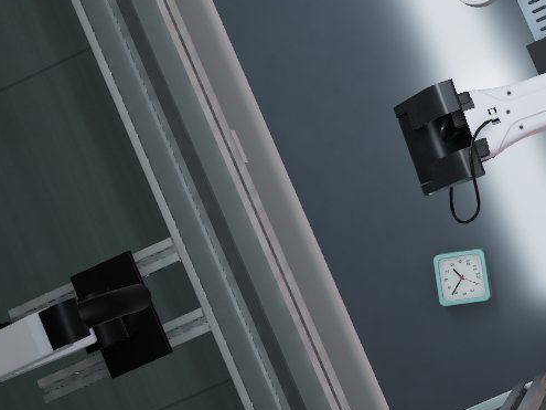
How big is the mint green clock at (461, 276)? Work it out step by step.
Actual span ≈ 6.0 cm
Edges: (436, 280), (489, 273)
Apparent span = √((489 − 436)² + (280 − 273)²) = 53 px
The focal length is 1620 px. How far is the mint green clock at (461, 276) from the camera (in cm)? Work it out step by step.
Distance from the camera = focal length × actual span ÷ apparent span = 1620 × 6.0 ÷ 53 = 183.4 cm
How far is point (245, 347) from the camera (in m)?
0.858
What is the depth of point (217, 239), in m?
0.873
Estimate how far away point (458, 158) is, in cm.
146.8
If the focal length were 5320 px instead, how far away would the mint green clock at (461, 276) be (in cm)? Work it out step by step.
Distance from the camera = focal length × actual span ÷ apparent span = 5320 × 6.0 ÷ 53 = 602.3 cm
